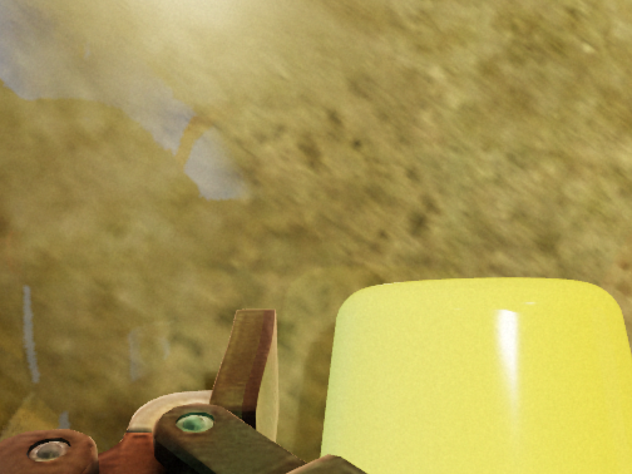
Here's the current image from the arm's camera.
[request] From where this photo was taken, how far away is the spot at (235, 334)? Answer in a sentence.
[reply] The camera sees the spot at (235, 334) at a depth of 0.145 m.
[request] Work out how far the spot at (242, 385) is from the camera's viewpoint. Tell me briefly.
[reply] The spot at (242, 385) sits 0.128 m from the camera.
[request] how far between the spot at (235, 334) and the spot at (78, 460)
Answer in a sentence.
[reply] A string stretched from the spot at (235, 334) to the spot at (78, 460) would measure 0.044 m.
[request] Need depth of the spot at (64, 439) from the camera. Tell me briefly.
[reply] The depth of the spot at (64, 439) is 0.110 m.
[request] What is the Euclidean distance between the spot at (146, 473) and the spot at (242, 385)? Answer in a sentence.
[reply] The actual distance between the spot at (146, 473) and the spot at (242, 385) is close to 0.022 m.
[request] Give me the depth of the spot at (78, 460). Answer in a sentence.
[reply] Relative to the camera, the spot at (78, 460) sits at a depth of 0.105 m.
[request] Give me the direct distance from the spot at (64, 439) to the spot at (115, 447). Answer in a sentence.
[reply] A string stretched from the spot at (64, 439) to the spot at (115, 447) would measure 0.010 m.
[request] How far away does the spot at (115, 447) sit from the point where this was shot? Tell me briefly.
[reply] The depth at the spot at (115, 447) is 0.118 m.
